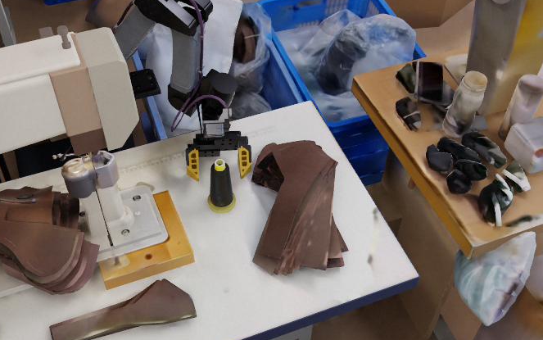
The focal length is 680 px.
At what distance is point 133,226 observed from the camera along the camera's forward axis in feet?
4.50

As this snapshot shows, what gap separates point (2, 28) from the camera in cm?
272.8

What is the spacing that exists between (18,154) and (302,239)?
152.1 centimetres

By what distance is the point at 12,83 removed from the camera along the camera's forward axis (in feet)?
3.40

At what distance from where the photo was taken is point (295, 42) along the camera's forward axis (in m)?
2.23

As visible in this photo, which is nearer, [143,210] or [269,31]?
[143,210]

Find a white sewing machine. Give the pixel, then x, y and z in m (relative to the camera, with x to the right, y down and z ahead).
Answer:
(70,100), at (-0.320, -0.111, 1.085)

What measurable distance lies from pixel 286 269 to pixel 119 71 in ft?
1.64

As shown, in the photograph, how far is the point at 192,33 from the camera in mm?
1330

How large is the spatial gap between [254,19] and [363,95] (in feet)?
1.71

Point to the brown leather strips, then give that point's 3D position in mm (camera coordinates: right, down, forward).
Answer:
[181,304], at (-167, 249, 1263)

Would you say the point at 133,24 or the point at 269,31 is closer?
the point at 133,24

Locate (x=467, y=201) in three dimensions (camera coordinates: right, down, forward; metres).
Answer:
(0.414, 0.066, 1.446)

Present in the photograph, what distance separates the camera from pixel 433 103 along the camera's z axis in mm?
1611

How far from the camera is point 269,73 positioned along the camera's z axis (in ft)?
6.82

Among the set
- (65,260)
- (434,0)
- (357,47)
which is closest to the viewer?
(65,260)

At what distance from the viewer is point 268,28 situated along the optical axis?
2.05 metres

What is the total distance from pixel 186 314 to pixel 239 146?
384 mm

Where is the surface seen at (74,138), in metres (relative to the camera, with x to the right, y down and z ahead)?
(-0.328, -0.053, 1.135)
